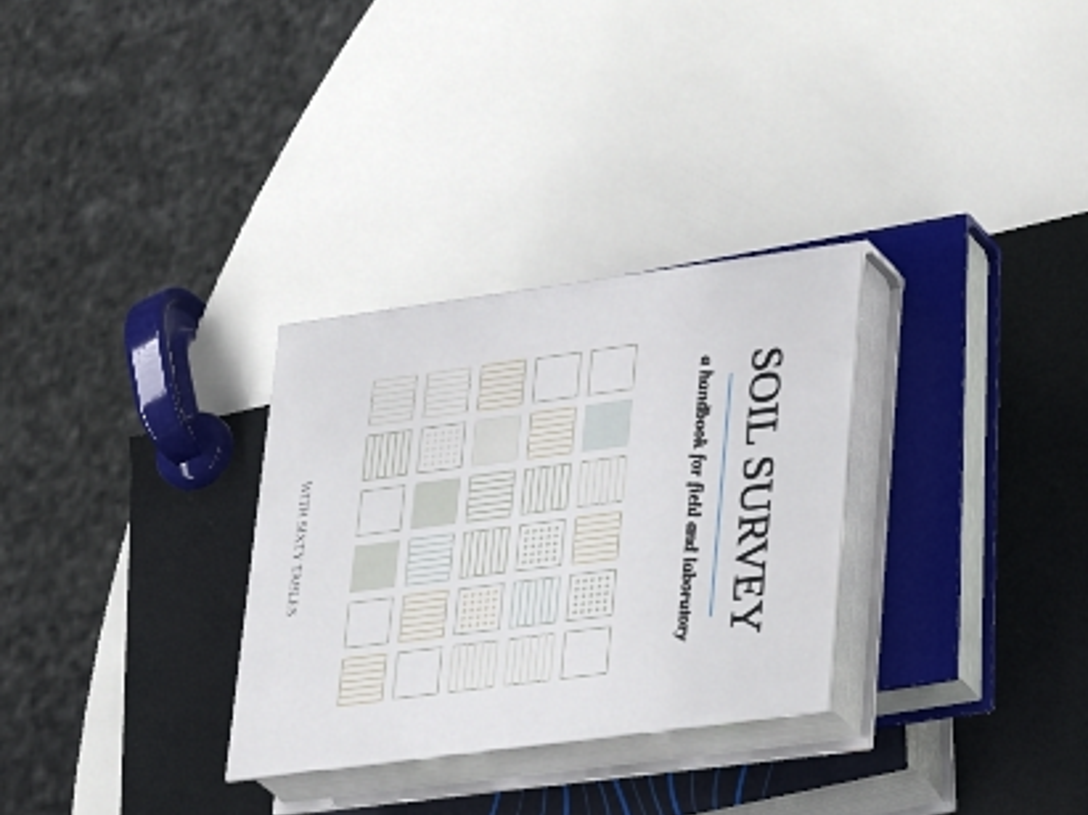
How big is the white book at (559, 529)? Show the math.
Actual size ≈ 23.8 cm
Endpoints: (252, 564), (889, 492)
Size in the image = √((889 - 252)² + (564 - 492)²) = 641 px
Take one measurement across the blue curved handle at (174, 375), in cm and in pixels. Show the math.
Actual size ≈ 8.0 cm
Endpoints: (158, 294), (197, 489)
Size in the image = √((197 - 158)² + (489 - 294)²) = 199 px
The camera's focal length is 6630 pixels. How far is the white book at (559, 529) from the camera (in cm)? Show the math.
Depth = focal length · actual size / size in the image = 6630 · 23.8 / 641 = 246.2 cm
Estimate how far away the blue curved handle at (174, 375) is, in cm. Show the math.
Depth = focal length · actual size / size in the image = 6630 · 8.0 / 199 = 266.5 cm
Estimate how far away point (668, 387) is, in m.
2.341
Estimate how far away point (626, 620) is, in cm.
230.3
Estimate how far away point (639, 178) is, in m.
2.534
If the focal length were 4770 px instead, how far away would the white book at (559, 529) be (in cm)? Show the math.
Depth = focal length · actual size / size in the image = 4770 · 23.8 / 641 = 177.1 cm
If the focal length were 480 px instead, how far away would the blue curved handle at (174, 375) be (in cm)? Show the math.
Depth = focal length · actual size / size in the image = 480 · 8.0 / 199 = 19.3 cm
